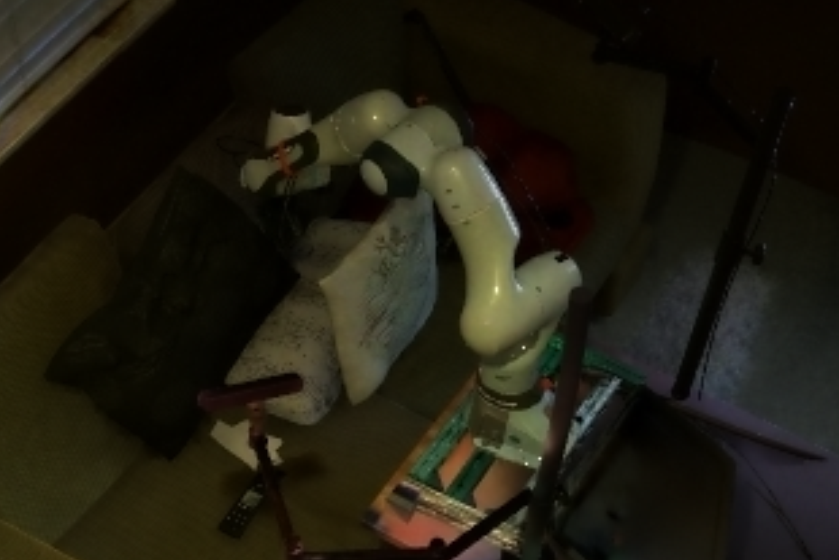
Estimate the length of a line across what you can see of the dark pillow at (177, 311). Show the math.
Actual span ~ 49.9 cm
Endpoints: (108, 416), (243, 214)
Span in the image = sqrt((243 - 108)**2 + (416 - 214)**2) = 243 px
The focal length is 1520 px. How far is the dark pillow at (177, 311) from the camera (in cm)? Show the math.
Distance from the camera = focal length * actual span / span in the image = 1520 * 49.9 / 243 = 312.1 cm
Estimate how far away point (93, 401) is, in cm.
308.1
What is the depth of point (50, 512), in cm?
317.1
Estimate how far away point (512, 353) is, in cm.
276.8
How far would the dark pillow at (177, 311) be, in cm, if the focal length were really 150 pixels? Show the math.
Distance from the camera = focal length * actual span / span in the image = 150 * 49.9 / 243 = 30.8 cm
